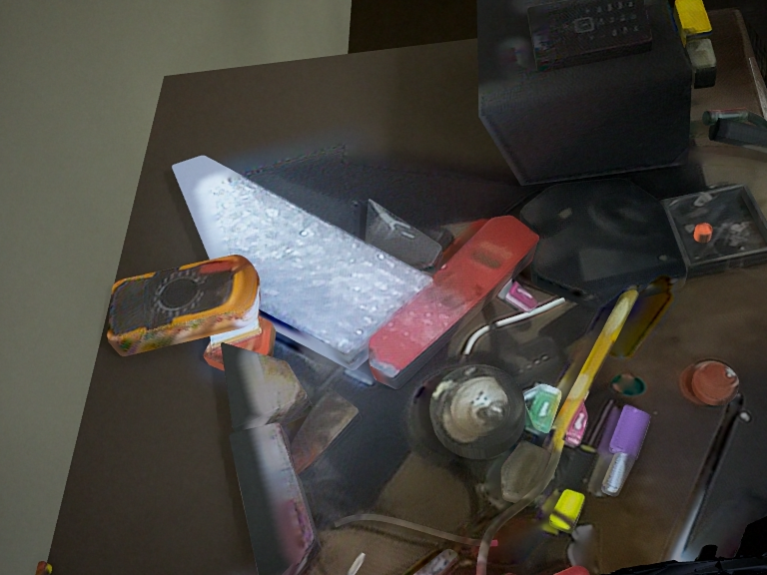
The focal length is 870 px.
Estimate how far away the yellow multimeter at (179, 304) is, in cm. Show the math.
True span ~ 12.8 cm
Edges: (109, 320), (259, 287)
Apparent span = sqrt((259 - 109)**2 + (320 - 287)**2) = 154 px
Distance = focal length * true span / apparent span = 870 * 12.8 / 154 = 72.3 cm
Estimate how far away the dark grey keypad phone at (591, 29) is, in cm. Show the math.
True span ~ 8.4 cm
Edges: (531, 40), (648, 20)
Apparent span = sqrt((648 - 531)**2 + (40 - 20)**2) = 119 px
Distance = focal length * true span / apparent span = 870 * 8.4 / 119 = 61.4 cm
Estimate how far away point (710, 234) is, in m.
0.670
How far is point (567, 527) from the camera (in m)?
0.566
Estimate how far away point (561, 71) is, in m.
0.631
